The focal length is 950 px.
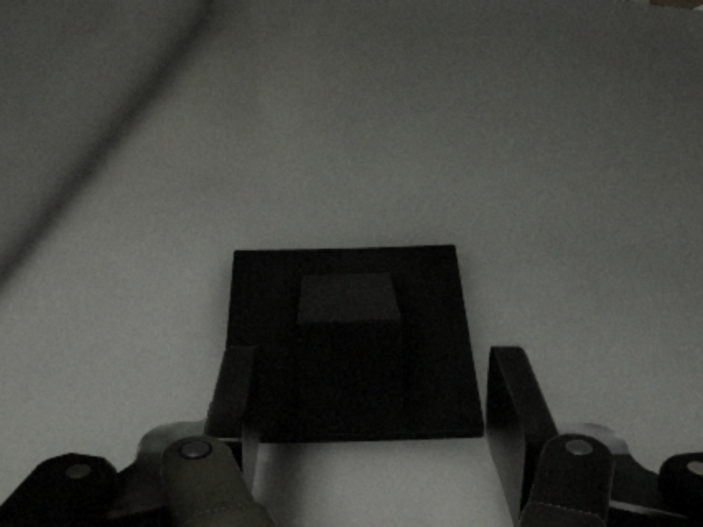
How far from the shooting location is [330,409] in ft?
0.765

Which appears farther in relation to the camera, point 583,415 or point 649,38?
point 649,38

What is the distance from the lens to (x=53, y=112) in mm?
295

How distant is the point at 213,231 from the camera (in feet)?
0.973

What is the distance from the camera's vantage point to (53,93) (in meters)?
0.293

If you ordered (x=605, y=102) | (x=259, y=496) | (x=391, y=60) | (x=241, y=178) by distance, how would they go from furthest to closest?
(x=391, y=60), (x=605, y=102), (x=241, y=178), (x=259, y=496)

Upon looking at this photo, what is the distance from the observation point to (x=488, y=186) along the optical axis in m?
0.311

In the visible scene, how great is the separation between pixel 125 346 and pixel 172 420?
0.100 ft

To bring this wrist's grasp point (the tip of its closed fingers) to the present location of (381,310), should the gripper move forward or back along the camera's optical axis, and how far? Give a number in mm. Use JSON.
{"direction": "forward", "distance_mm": 30}

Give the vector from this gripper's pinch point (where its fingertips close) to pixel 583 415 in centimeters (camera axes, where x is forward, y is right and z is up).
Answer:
(3.5, 5.4, -1.3)

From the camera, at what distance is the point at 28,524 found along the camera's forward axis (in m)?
0.139

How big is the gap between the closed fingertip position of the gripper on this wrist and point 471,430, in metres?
0.039

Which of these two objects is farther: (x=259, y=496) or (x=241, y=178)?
(x=241, y=178)

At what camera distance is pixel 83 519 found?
145 millimetres

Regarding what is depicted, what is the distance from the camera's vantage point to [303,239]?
0.293m

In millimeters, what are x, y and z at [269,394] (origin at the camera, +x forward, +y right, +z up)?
(243, -21, -34)

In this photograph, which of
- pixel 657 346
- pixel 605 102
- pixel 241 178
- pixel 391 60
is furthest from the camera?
pixel 391 60

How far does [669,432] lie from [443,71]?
0.174 m

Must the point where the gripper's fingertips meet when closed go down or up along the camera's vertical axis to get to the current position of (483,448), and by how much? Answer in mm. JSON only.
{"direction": "down", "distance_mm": 20}

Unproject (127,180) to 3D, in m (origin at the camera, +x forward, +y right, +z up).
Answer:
(0.316, -0.075, 0.028)

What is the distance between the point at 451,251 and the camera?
281mm

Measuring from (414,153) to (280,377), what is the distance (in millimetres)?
110

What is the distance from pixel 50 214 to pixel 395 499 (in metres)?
0.151

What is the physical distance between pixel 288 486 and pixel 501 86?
0.187 meters

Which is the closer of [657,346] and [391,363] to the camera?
[391,363]

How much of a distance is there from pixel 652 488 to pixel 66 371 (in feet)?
0.522

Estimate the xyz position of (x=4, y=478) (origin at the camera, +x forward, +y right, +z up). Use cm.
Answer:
(23.0, -8.5, -5.2)
